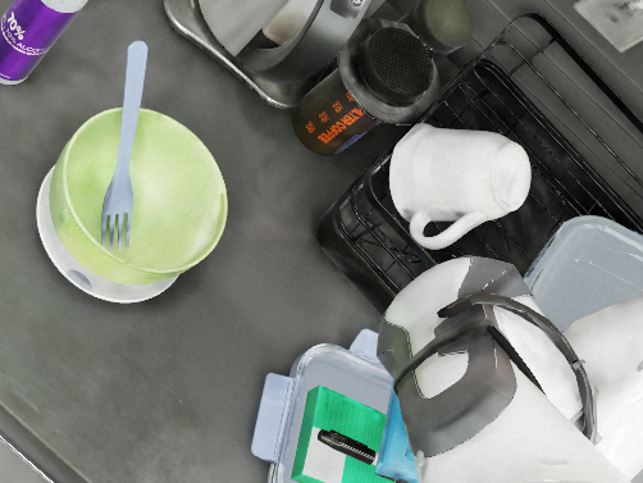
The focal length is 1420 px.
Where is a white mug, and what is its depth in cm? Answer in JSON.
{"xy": [425, 192], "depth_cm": 124.3}
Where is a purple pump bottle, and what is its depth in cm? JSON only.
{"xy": [51, 13], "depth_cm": 110.5}
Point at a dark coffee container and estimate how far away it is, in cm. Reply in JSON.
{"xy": [369, 74], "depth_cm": 122.1}
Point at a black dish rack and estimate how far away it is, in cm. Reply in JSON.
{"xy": [495, 106], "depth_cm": 142.5}
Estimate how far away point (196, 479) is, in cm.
115.5
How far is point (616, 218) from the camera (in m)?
1.417
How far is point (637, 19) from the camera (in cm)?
129.1
